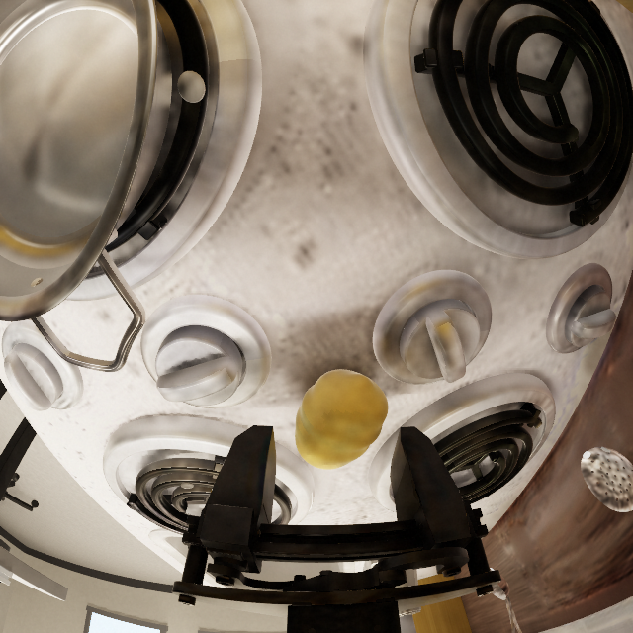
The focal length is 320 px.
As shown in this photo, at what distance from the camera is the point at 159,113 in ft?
0.175

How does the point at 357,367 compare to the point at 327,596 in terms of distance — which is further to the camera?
the point at 357,367

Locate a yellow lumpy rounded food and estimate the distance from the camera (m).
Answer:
(341, 401), 0.108 m

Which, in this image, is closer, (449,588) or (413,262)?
(449,588)

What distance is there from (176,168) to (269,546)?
111 millimetres

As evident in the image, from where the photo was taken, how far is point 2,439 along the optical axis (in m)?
0.997

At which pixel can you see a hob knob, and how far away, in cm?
(593, 316), 12.0 cm

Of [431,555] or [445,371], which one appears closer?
[431,555]

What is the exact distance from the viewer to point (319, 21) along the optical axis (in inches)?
2.71

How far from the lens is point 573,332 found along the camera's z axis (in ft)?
0.408

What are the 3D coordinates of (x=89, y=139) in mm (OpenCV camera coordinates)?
(-62, -48, 62)

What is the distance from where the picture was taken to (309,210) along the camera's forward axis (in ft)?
0.328

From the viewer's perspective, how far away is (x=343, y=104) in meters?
0.084

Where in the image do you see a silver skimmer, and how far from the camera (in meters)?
(615, 495), 0.097 meters

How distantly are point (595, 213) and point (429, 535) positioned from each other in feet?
0.429

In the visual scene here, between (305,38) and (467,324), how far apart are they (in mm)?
117

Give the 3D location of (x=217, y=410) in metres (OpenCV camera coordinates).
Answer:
(-0.046, 0.044, 0.139)

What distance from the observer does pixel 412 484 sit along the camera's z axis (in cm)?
8.9

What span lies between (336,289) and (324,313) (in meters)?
0.010

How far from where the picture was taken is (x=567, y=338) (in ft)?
0.437
